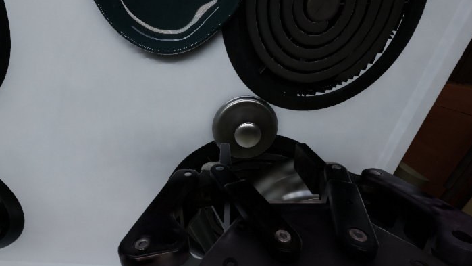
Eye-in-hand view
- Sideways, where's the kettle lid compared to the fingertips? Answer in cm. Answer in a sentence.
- That's 0.8 centimetres to the left.
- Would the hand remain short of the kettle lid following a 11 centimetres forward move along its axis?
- no
